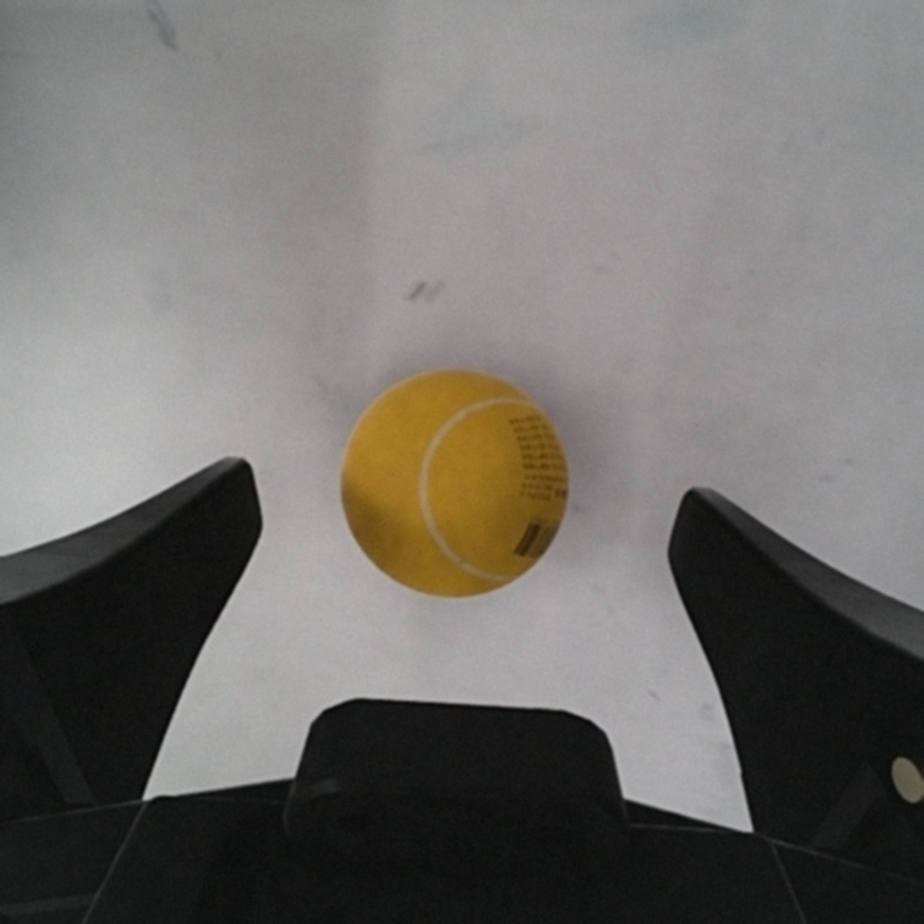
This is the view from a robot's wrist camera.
To grasp the yellow tennis ball seen at (485,490), the gripper must open about 0.053m.
